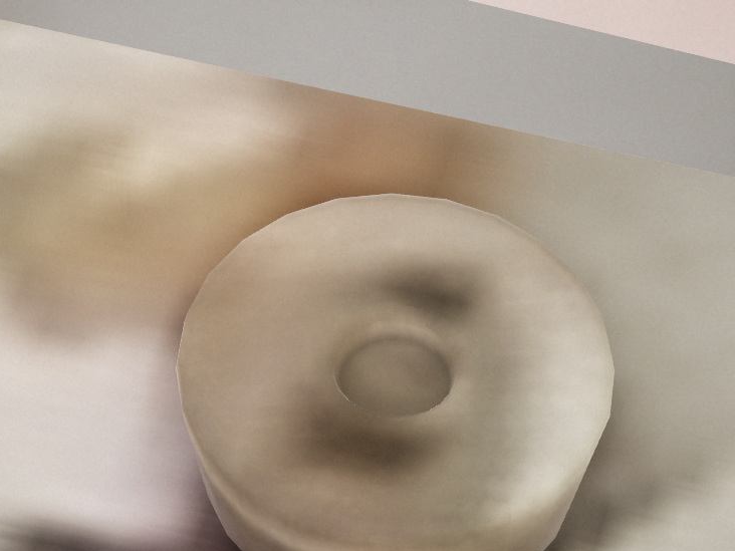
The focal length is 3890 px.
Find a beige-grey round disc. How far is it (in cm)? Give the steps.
Location: (465, 427)
Opposite edges: (198, 464), (607, 336)
Size in the image = √((607 − 198)² + (464 − 336)²) = 429 px
Physical size ≈ 6.3 cm
Distance = focal length × physical size / size in the image = 3890 × 6.3 / 429 = 57.1 cm
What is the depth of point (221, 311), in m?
0.565
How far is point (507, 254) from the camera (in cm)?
57.1
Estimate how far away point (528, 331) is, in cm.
56.2
